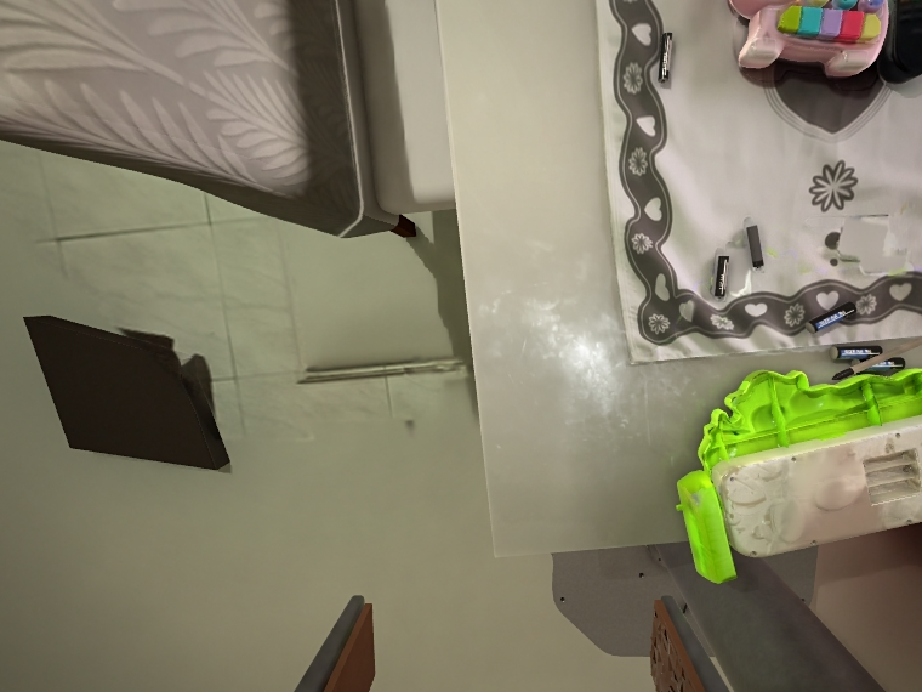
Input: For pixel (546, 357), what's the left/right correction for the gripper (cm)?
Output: Close to 3.6 centimeters to the right.
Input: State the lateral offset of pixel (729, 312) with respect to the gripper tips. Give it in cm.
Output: Around 23.5 centimeters to the right.
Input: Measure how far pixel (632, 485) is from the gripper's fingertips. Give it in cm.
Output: roughly 40.5 centimeters
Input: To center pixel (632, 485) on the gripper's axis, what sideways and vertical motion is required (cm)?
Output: Move the gripper 13.7 centimeters to the right and 11.6 centimeters down.
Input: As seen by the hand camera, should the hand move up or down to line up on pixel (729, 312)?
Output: Direction: up.
